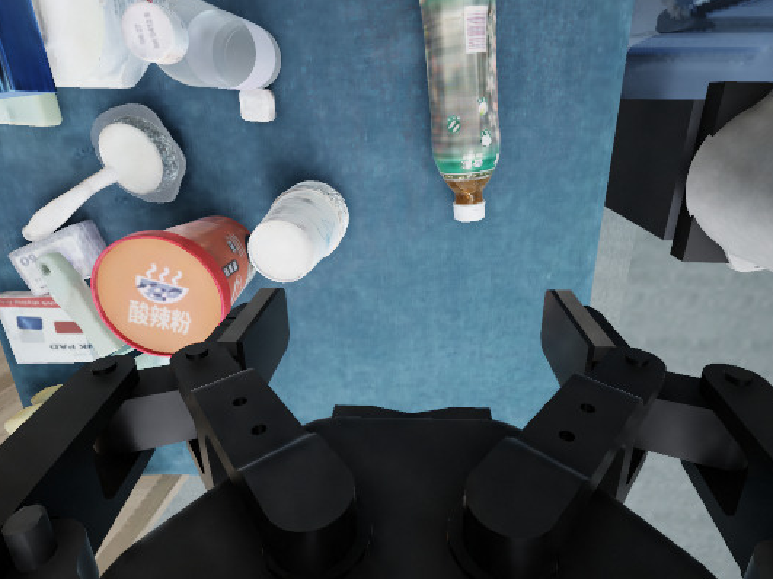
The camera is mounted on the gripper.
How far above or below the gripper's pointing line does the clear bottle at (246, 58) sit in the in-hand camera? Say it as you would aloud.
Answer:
Up by ten centimetres
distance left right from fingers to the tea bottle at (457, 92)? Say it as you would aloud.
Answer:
Right by three centimetres
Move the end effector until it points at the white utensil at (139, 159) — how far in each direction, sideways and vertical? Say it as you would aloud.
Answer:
Left by twenty-six centimetres and up by one centimetre
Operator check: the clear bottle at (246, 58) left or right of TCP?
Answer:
Left
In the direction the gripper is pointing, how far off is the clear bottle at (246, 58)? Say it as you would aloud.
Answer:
Twenty-two centimetres
